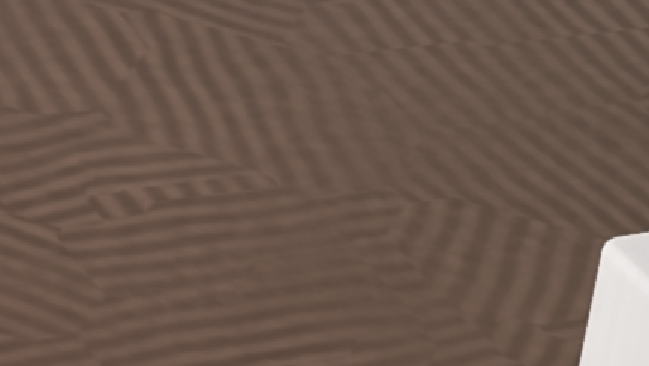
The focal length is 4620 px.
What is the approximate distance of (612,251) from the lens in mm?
504

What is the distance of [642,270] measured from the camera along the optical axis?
0.500m

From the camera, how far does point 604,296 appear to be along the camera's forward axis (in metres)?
0.506

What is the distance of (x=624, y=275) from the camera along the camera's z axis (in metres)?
0.502
